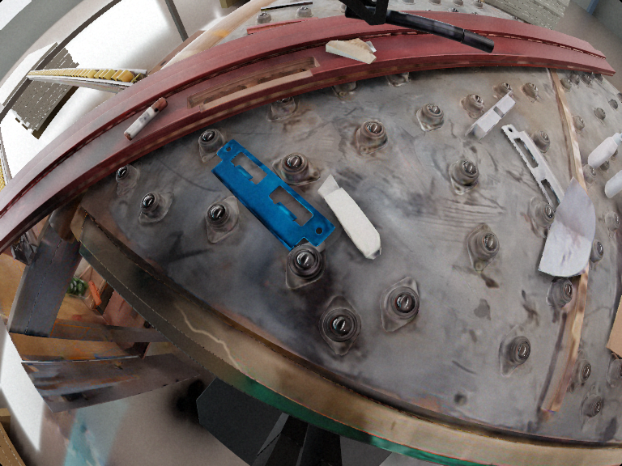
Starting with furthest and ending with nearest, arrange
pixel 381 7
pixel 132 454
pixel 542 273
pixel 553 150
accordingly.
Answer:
pixel 132 454 → pixel 553 150 → pixel 542 273 → pixel 381 7

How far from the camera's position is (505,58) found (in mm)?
256

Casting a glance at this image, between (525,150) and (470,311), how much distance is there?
8.37 inches

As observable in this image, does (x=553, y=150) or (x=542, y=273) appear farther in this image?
(x=553, y=150)

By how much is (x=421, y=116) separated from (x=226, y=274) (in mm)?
250

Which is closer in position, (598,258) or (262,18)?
(598,258)

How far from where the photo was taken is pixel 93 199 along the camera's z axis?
0.828ft

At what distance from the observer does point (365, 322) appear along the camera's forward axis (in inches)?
7.55

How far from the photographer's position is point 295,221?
0.733 feet

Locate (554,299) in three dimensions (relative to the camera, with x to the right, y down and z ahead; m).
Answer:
(0.237, 0.065, 0.177)

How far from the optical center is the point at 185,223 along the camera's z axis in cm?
22.9

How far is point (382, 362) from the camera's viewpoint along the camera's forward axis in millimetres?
180

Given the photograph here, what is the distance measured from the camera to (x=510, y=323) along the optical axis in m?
0.178

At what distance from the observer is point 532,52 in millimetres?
259

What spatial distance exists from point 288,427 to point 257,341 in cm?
36.5

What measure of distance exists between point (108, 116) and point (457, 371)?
0.442 meters

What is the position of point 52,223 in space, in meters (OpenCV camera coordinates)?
(-0.359, -0.013, 0.246)
